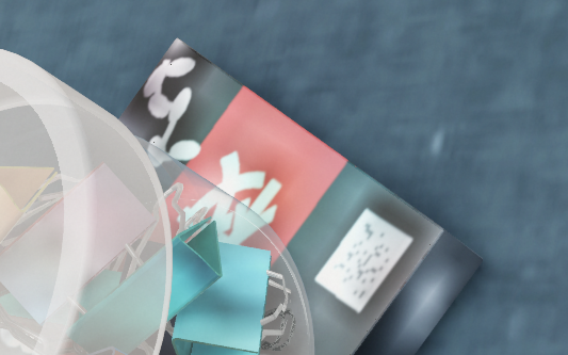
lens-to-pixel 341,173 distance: 0.319 m.
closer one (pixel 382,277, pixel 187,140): Pixel 382,277.
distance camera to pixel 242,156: 0.337 m.
